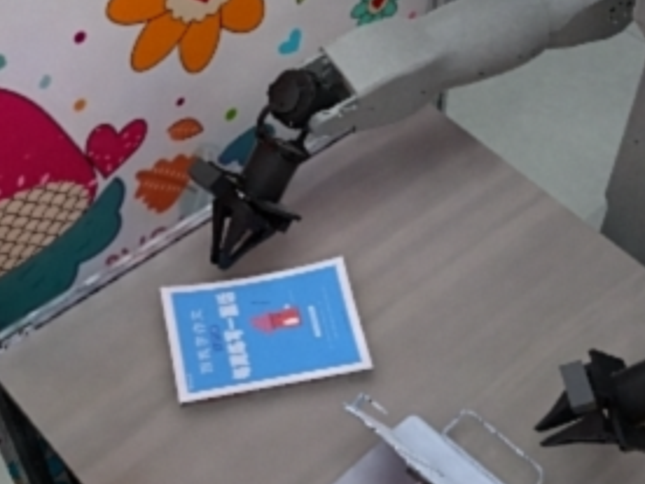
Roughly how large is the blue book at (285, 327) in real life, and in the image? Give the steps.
Physical size ~ 22.3 cm
Edge pixels: (170, 348), (357, 314)
Size in the image = sqrt((357 - 170)**2 + (348 - 314)**2) = 190 px
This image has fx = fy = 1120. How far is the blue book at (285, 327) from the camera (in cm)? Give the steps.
Distance from the camera = focal length * physical size / size in the image = 1120 * 22.3 / 190 = 131.5 cm
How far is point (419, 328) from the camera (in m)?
1.35
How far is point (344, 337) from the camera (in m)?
1.32
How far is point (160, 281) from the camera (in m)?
1.39
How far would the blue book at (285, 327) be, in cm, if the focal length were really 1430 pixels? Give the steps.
Distance from the camera = focal length * physical size / size in the image = 1430 * 22.3 / 190 = 167.8 cm
